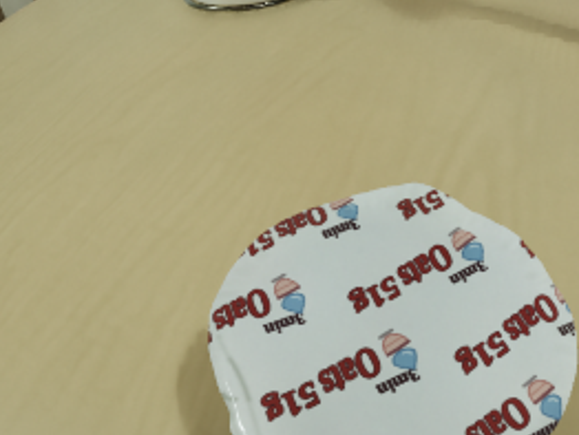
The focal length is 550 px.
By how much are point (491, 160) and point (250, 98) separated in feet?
0.609

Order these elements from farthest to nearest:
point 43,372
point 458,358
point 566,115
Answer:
1. point 566,115
2. point 43,372
3. point 458,358

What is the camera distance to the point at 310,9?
533mm

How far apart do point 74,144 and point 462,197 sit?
0.928 ft

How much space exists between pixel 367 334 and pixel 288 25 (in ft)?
1.397

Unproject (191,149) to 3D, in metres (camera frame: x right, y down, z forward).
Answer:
(-0.068, -0.047, 0.372)

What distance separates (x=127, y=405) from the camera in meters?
0.235

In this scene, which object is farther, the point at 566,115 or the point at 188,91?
the point at 188,91

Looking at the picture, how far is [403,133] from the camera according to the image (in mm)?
361

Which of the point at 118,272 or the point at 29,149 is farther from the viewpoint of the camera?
the point at 29,149

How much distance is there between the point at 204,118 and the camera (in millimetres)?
399

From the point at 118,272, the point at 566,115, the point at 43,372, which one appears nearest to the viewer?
the point at 43,372

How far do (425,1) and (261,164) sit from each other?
30.7 centimetres

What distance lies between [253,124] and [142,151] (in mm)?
80

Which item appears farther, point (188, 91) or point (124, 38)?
point (124, 38)

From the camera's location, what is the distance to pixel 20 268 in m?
0.307

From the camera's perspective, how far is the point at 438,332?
0.138 metres

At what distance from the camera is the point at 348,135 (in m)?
0.364

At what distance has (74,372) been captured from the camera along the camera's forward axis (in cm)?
25.1

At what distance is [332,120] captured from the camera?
380 mm

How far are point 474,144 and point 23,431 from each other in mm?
313

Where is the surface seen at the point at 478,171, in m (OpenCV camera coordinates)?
(0.116, -0.029, 0.325)

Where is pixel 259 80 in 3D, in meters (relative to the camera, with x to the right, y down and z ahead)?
(-0.025, -0.109, 0.432)
